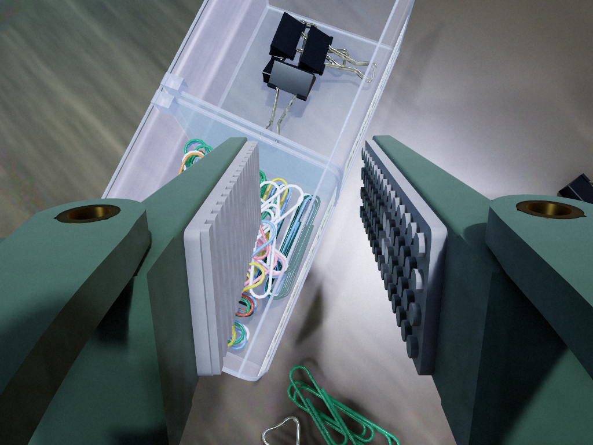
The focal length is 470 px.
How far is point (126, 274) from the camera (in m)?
0.041
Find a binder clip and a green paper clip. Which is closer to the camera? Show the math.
Binder clip: at (288, 42), depth ≈ 22.1 cm
Green paper clip: at (297, 390), depth ≈ 19.2 cm
Depths: 19.2 < 22.1
Closer: green paper clip
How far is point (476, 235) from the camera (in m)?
0.053
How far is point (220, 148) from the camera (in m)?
0.106
